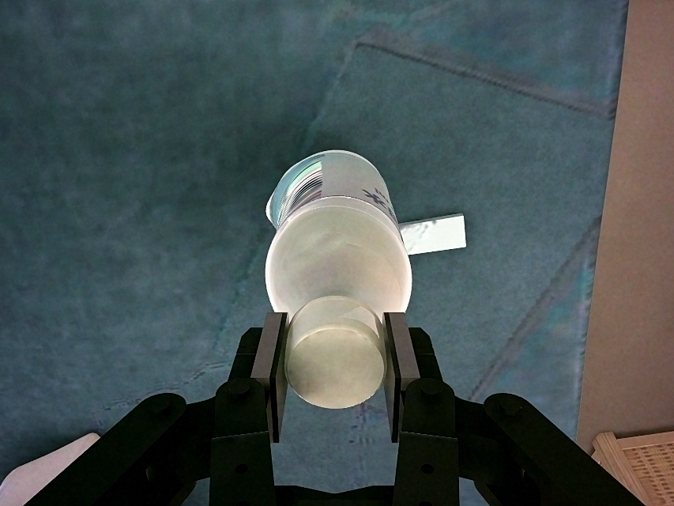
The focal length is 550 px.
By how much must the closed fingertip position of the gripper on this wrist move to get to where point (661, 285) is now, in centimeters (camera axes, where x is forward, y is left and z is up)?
(100.1, -70.0, -3.9)

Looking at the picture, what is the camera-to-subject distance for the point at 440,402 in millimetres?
132

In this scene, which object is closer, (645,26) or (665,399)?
(645,26)

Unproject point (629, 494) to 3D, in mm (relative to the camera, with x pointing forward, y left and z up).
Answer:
(107, -57, -47)

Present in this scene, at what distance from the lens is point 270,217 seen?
28.8cm

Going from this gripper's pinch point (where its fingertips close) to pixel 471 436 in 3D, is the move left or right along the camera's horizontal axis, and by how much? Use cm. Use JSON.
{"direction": "right", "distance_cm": 3.2}

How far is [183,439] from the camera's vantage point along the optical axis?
5.05 inches

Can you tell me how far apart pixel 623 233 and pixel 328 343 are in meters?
1.142

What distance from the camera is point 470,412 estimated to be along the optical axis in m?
0.136

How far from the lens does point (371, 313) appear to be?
171 mm

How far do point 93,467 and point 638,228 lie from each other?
121.6 centimetres

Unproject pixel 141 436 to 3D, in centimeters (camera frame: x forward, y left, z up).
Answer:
(12.2, 4.4, -4.1)

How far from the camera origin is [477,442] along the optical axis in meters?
0.130

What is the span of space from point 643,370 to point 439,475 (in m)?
1.376

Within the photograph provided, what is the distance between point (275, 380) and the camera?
5.63 inches

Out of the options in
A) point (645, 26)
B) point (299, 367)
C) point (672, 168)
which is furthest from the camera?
point (672, 168)

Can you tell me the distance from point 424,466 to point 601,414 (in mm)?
1419

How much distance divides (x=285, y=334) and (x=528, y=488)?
0.078 m

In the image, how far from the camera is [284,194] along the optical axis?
25.5 centimetres

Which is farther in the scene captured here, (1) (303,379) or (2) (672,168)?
(2) (672,168)

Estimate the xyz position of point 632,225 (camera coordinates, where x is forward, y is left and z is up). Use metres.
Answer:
(1.122, -0.607, 0.056)

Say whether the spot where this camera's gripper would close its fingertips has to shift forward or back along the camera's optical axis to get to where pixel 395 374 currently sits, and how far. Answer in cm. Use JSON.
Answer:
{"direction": "back", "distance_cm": 3.1}

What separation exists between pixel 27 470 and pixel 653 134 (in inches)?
44.09

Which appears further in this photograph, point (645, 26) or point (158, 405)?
point (645, 26)

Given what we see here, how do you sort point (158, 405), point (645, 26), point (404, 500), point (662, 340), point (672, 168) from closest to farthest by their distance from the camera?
point (404, 500) → point (158, 405) → point (645, 26) → point (672, 168) → point (662, 340)

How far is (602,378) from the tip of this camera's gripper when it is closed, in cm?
130.2

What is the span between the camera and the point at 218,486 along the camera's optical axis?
10.3cm
